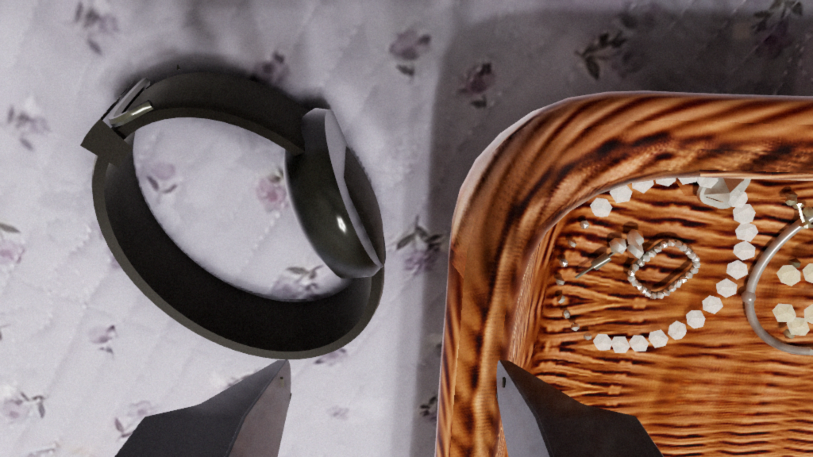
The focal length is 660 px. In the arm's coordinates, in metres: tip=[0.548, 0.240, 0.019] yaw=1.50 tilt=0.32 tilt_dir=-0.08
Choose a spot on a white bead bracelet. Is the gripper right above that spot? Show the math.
White bead bracelet: pixel (734, 196)
Where the gripper would land: (400, 184)
Error right in the image ≈ 0.088 m
Error up in the image ≈ 0.001 m
Image right, in the arm's axes = (cos(yaw), sin(yaw)) = (cos(1.50), sin(1.50)) = (0.071, 0.997)
Image up, in the arm's axes = (-sin(yaw), cos(yaw)) = (-0.997, 0.071)
Move = error right * image right + error up * image up = 0.088 * (0.071, 0.997) + 0.001 * (-0.997, 0.071) = (0.005, 0.088) m
New position = tip + move = (0.548, 0.240) + (0.005, 0.088) = (0.553, 0.328) m
Distance to move = sqrt(0.005^2 + 0.088^2) = 0.088 m
Lined up (within 0.02 m)? 0.088 >= 0.02, so no
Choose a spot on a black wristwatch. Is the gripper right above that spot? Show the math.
Black wristwatch: pixel (342, 205)
Where the gripper would land: (400, 184)
Error right in the image ≈ -0.013 m
Error up in the image ≈ 0.011 m (measured in the arm's xy plane; from this camera angle, the point appears below the landing spot)
Image right, in the arm's axes = (cos(yaw), sin(yaw)) = (cos(1.50), sin(1.50)) = (0.071, 0.997)
Image up, in the arm's axes = (-sin(yaw), cos(yaw)) = (-0.997, 0.071)
Move = error right * image right + error up * image up = -0.013 * (0.071, 0.997) + 0.011 * (-0.997, 0.071) = (-0.012, -0.012) m
New position = tip + move = (0.548, 0.240) + (-0.012, -0.012) = (0.536, 0.228) m
Distance to move = sqrt((-0.012)^2 + (-0.012)^2) = 0.017 m
Lined up (within 0.02 m)? 0.017 < 0.02, so yes
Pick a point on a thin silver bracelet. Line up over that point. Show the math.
Thin silver bracelet: pixel (785, 235)
Where the gripper would land: (400, 184)
Error right in the image ≈ 0.107 m
Error up in the image ≈ -0.012 m
Image right, in the arm's axes = (cos(yaw), sin(yaw)) = (cos(1.50), sin(1.50)) = (0.071, 0.997)
Image up, in the arm's axes = (-sin(yaw), cos(yaw)) = (-0.997, 0.071)
Move = error right * image right + error up * image up = 0.107 * (0.071, 0.997) + (-0.012) * (-0.997, 0.071) = (0.020, 0.106) m
New position = tip + move = (0.548, 0.240) + (0.020, 0.106) = (0.568, 0.346) m
Distance to move = sqrt(0.020^2 + 0.106^2) = 0.108 m
Lined up to begin with (within 0.02 m)? 0.108 >= 0.02, so no
